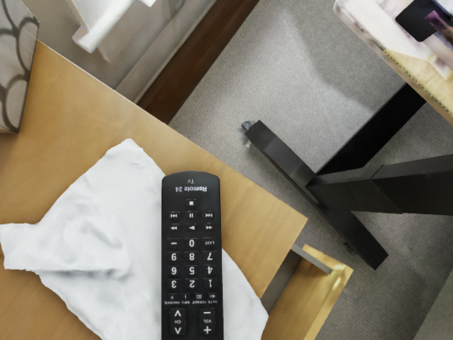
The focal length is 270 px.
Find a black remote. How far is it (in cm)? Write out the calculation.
Pixel: (201, 316)
Edges: (161, 305), (223, 305)
Size in the image = 223 - 161 = 62 px
True size ~ 4.9 cm
Distance = focal length * true size / size in the image = 270 * 4.9 / 62 = 21.3 cm
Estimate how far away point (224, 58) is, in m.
1.05
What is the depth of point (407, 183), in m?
0.50
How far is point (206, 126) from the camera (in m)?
1.02
